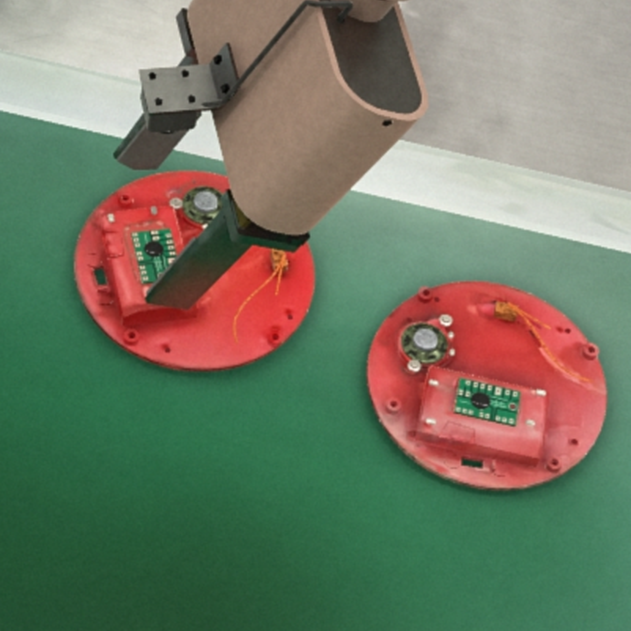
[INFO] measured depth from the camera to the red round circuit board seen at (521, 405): 122 cm
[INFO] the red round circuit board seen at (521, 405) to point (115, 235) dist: 23 cm
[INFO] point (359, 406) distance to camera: 123 cm
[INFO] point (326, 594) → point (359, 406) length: 11 cm
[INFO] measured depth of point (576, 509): 121 cm
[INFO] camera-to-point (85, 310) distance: 124 cm
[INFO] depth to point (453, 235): 130 cm
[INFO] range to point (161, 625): 115 cm
